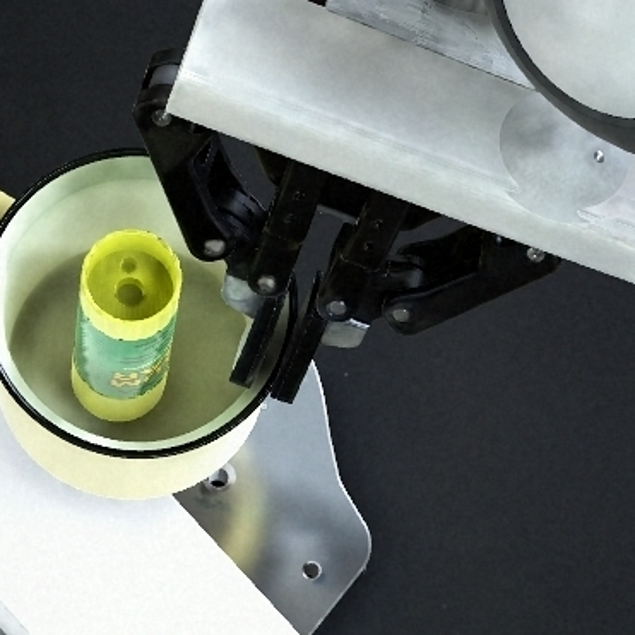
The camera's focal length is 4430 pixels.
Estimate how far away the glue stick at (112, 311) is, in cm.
128.5
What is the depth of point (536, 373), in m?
1.498
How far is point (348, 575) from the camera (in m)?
1.460
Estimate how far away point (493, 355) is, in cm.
149.9
